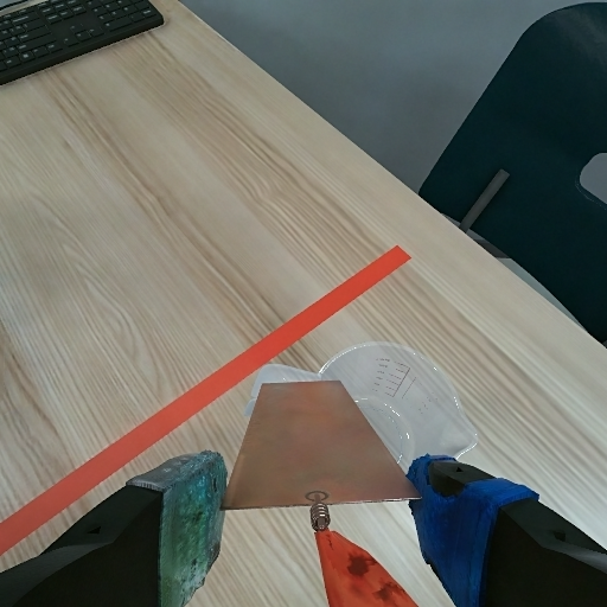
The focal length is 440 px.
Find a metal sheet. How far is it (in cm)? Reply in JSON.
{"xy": [338, 458], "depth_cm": 12.1}
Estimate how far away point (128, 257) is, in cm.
42.2
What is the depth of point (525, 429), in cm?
34.3
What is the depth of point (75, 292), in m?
0.403
